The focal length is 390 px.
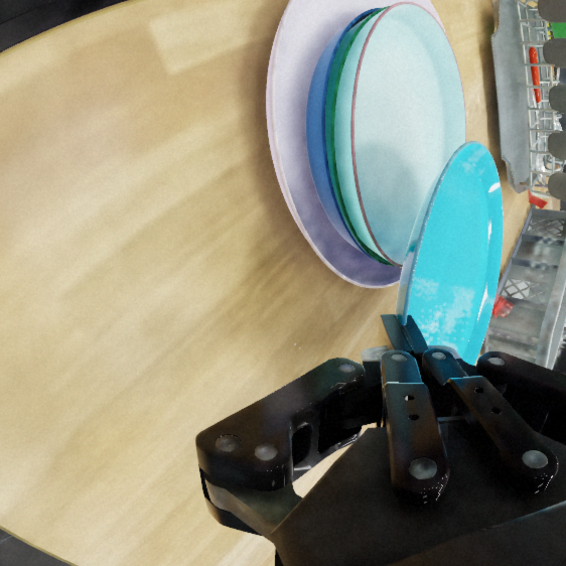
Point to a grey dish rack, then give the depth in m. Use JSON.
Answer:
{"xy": [508, 12], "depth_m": 0.390}

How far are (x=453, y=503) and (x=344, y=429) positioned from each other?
2.37 inches

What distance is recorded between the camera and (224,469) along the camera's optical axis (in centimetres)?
8.2

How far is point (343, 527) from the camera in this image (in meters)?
0.062

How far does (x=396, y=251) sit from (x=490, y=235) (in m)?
0.078

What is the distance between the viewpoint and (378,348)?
0.454ft

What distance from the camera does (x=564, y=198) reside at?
413mm

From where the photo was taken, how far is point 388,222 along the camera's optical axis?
0.258m

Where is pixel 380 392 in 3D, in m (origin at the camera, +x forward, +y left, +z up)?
(0.116, -0.030, -0.035)

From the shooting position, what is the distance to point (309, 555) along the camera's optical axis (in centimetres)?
5.7

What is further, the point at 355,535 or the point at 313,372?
the point at 313,372

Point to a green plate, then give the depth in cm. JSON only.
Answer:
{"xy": [331, 100], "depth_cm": 17.9}

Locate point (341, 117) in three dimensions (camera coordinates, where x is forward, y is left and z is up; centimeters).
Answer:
(17.8, -2.8, 8.2)

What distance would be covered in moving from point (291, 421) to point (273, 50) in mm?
160

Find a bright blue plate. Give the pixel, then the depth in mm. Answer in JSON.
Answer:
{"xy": [463, 250], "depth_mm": 219}

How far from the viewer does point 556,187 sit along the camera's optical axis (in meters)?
0.417

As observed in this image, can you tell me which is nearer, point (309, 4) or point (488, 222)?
point (309, 4)

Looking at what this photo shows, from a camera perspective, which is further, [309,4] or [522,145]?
[522,145]

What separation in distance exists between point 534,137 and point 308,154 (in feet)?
1.905

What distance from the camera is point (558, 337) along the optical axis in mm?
727
